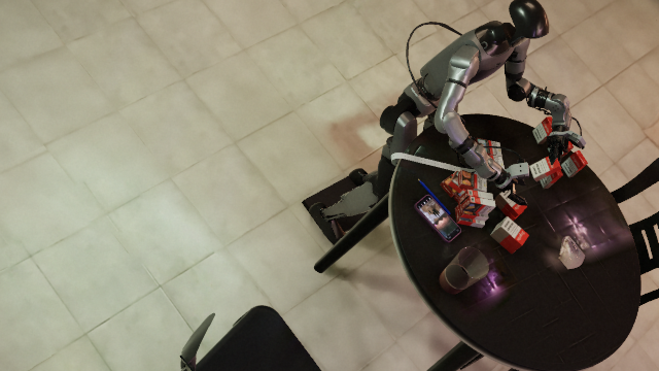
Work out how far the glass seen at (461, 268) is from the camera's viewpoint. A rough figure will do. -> about 3.2 m
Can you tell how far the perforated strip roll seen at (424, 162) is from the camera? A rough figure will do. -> about 3.4 m
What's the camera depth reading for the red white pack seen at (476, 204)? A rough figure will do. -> about 3.3 m
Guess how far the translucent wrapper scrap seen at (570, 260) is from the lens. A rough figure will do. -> about 3.5 m
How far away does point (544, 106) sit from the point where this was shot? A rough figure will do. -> about 3.5 m
